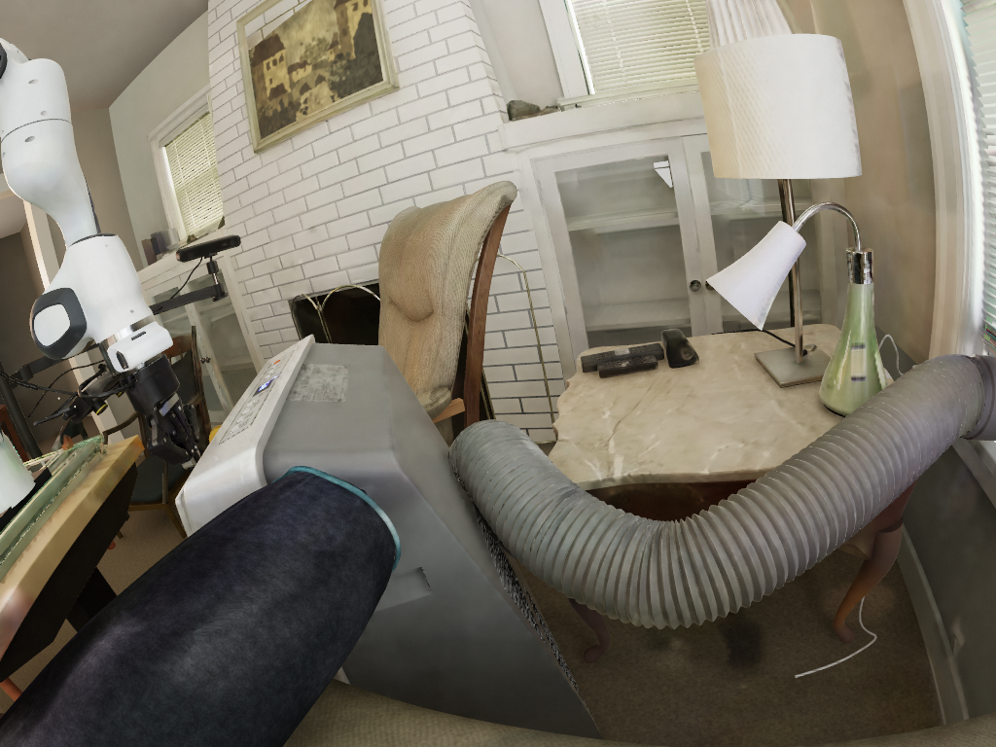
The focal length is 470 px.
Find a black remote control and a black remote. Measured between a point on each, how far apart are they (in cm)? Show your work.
Black remote control: pixel (586, 361), depth ~ 104.1 cm
Black remote: pixel (617, 366), depth ~ 99.0 cm
Difference in the image plane ~ 6.0 cm
Depth difference = 104.1 - 99.0 = 5.1 cm
Distance = sqrt(difference in the image plane**2 + depth difference**2) = sqrt(6.0**2 + 5.1**2) = 7.9 cm
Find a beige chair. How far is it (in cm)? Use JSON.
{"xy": [419, 302], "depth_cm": 113.0}
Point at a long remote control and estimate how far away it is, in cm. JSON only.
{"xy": [676, 344], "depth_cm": 99.3}
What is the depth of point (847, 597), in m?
0.713
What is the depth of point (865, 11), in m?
0.653
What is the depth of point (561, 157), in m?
1.438
